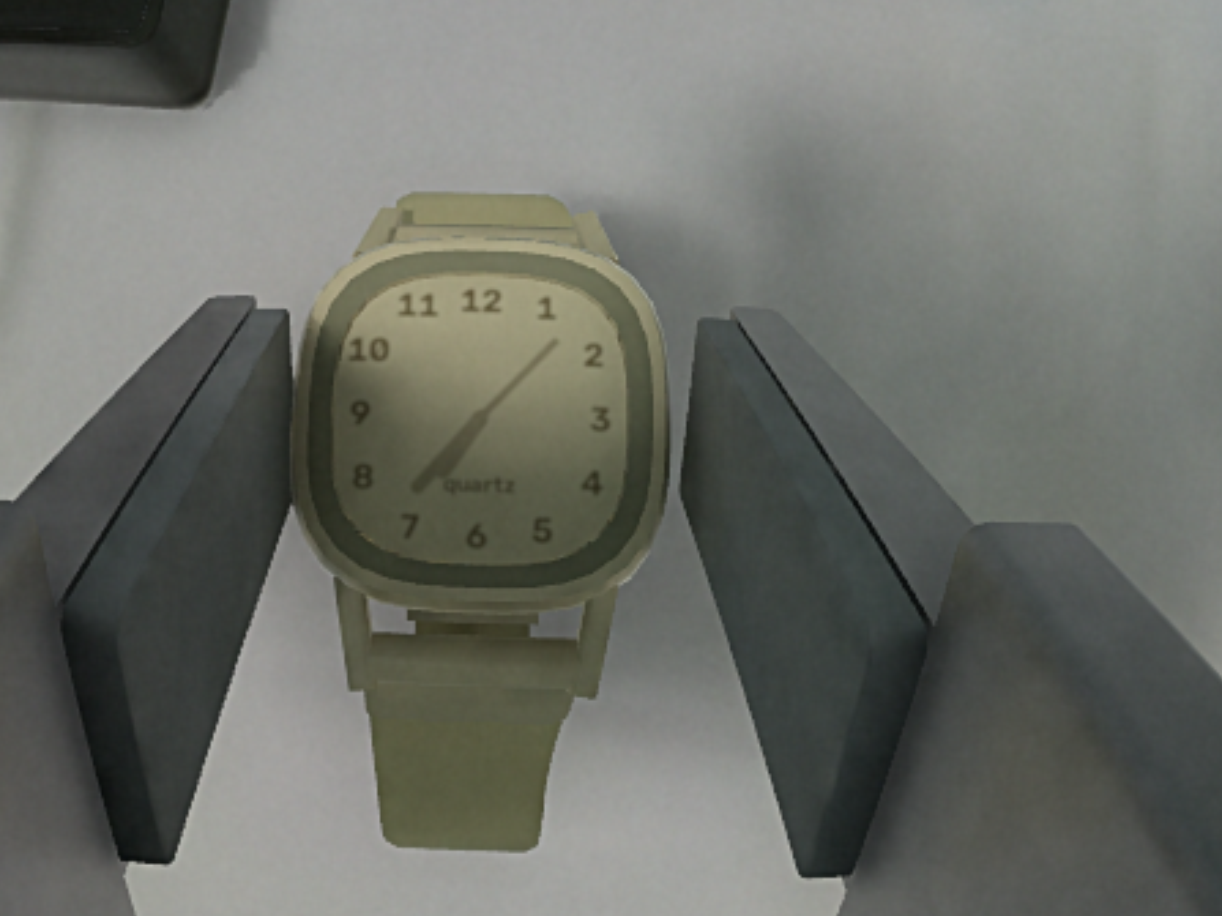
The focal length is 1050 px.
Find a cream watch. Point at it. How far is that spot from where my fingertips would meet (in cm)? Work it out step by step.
Where the fingertips would meet: pixel (491, 400), depth ≈ 9.3 cm
Cream watch: pixel (553, 452), depth ≈ 9.1 cm
Ahead = object depth - fingertip depth = 9.1 - 9.3 = -0.2 cm
Right of the fingertips ≈ 0.5 cm
Down from the fingertips ≈ 0.5 cm
Distance = √(ahead² + right² + down²) = √((-0.2)² + 0.5² + 0.5²) = 0.7 cm
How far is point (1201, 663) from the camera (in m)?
0.033
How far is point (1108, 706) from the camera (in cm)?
3.2
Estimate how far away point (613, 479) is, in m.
0.091
